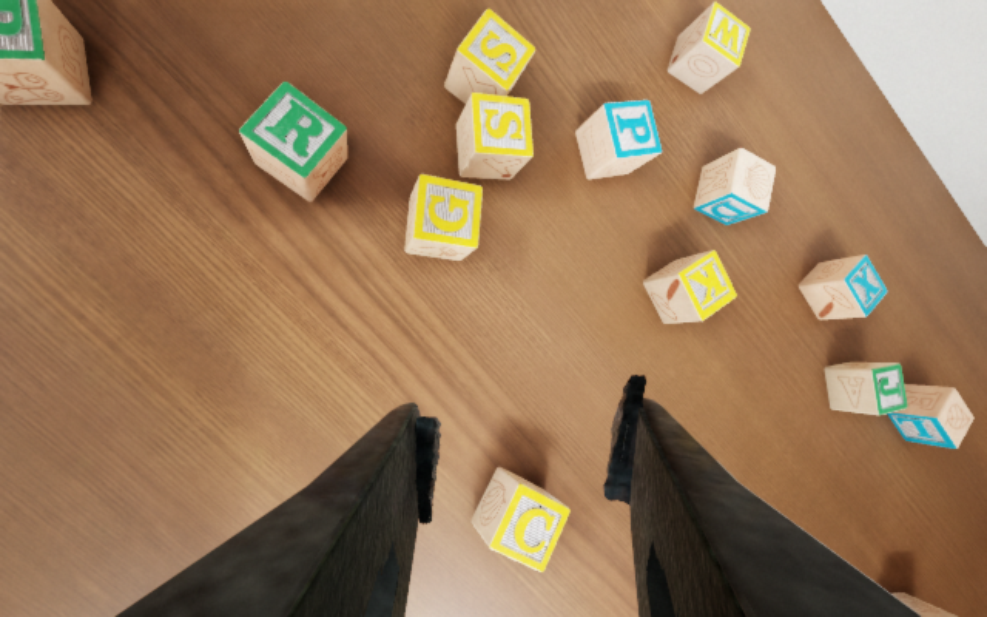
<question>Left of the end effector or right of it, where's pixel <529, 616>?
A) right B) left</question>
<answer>A) right</answer>
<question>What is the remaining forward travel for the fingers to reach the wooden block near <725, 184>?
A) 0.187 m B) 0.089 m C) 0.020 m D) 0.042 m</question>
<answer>A) 0.187 m</answer>
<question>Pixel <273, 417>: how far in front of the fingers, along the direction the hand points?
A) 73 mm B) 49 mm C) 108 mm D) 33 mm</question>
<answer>A) 73 mm</answer>
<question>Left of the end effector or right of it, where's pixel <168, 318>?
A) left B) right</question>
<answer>A) left</answer>
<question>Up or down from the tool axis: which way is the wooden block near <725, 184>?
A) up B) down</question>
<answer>A) up</answer>
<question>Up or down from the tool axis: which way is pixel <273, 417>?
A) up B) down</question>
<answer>B) down</answer>
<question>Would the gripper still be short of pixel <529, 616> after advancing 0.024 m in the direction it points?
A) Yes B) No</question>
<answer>A) Yes</answer>
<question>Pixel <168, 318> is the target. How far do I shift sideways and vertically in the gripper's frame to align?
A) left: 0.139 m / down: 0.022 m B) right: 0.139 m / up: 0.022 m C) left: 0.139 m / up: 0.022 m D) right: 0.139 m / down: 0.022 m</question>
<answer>A) left: 0.139 m / down: 0.022 m</answer>
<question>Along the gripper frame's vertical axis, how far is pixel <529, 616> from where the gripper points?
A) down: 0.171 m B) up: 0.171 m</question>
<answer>A) down: 0.171 m</answer>
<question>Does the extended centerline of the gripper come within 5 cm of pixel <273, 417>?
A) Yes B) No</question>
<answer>B) No</answer>
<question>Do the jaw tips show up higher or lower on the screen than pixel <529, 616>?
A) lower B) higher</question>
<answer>B) higher</answer>
